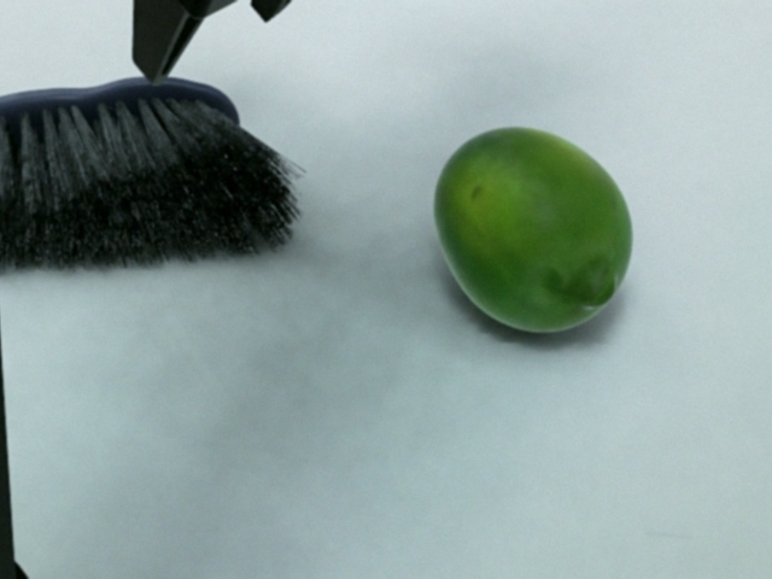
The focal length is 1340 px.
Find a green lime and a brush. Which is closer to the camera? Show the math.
Green lime: at (567, 252), depth ≈ 43.3 cm
Brush: at (59, 135), depth ≈ 53.2 cm
Depths: 43.3 < 53.2
Closer to the camera: green lime
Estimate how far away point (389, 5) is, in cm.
67.0
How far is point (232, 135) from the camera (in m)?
0.496
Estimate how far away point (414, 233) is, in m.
0.523
